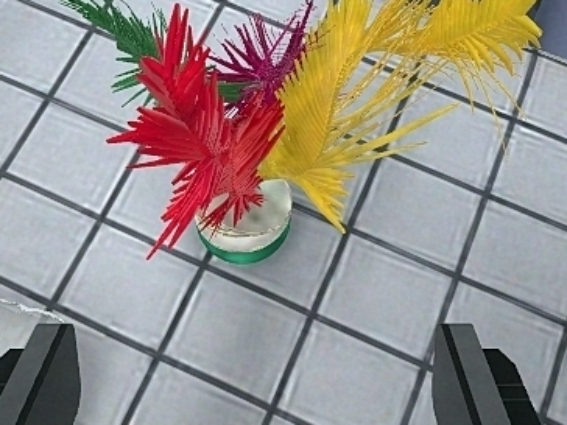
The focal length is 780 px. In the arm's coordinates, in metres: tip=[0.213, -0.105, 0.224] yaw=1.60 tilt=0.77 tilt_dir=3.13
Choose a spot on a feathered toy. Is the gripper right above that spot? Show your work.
Feathered toy: at (237, 212)
Spot straight below the gripper: (253, 394)
Offset right in the image ≈ -0.006 m
Offset up in the image ≈ 0.056 m
Image right, in the arm's axes = (cos(yaw), sin(yaw)) = (cos(1.60), sin(1.60)) = (-0.029, 1.000)
Image up, in the arm's axes = (-sin(yaw), cos(yaw)) = (-1.000, -0.029)
Move = offset right × image right + offset up × image up = -0.006 × (-0.029, 1.000) + 0.056 × (-1.000, -0.029) = (-0.056, -0.008) m
New position = tip + move = (0.213, -0.105) + (-0.056, -0.008) = (0.157, -0.113) m
Length of the move = √((-0.056)² + (-0.008)²) = 0.057 m
Lined up (within 0.02 m)? 0.057 ≥ 0.02, so no
